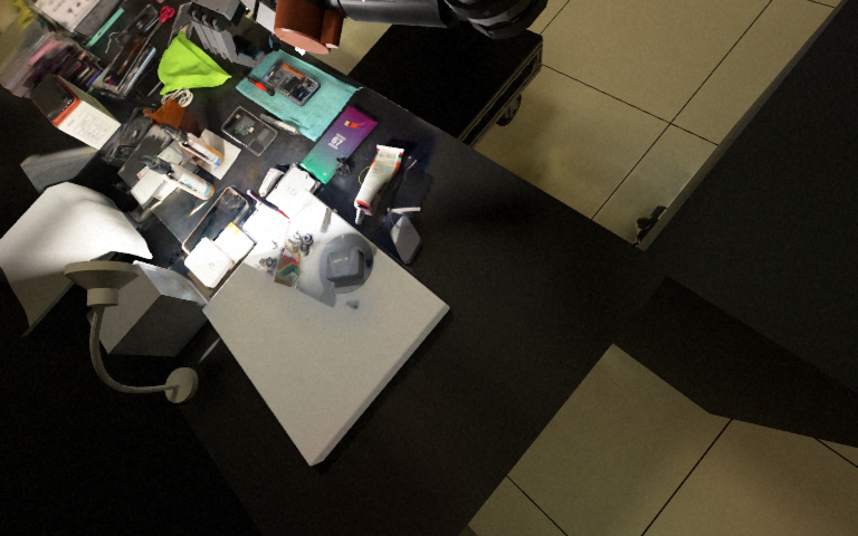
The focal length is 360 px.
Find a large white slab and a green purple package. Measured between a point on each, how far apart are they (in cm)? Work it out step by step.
Large white slab: pixel (335, 360), depth: about 59.5 cm
Green purple package: pixel (325, 151), depth: about 75.2 cm
Difference in the image plane: about 40.0 cm
Depth difference = 75.2 - 59.5 = 15.7 cm
Straight-line distance = sqrt(difference in the image plane^2 + depth difference^2) = sqrt(40.0^2 + 15.7^2) = 43.0 cm
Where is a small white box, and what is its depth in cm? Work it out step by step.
Location: (206, 258)
Edges: (196, 275), (221, 250)
Size in the image = sqrt((221 - 196)^2 + (275 - 250)^2) = 35 px
True size: about 7.0 cm
Distance = focal length * true size / size in the image = 360 * 7.0 / 35 = 72.0 cm
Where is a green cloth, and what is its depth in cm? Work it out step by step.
Location: (177, 64)
Edges: (170, 91), (205, 53)
Size in the image = sqrt((205 - 170)^2 + (91 - 53)^2) = 52 px
True size: about 13.4 cm
Distance = focal length * true size / size in the image = 360 * 13.4 / 52 = 92.8 cm
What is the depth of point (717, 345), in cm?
65.0
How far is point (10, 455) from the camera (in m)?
0.436
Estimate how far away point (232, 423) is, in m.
0.651
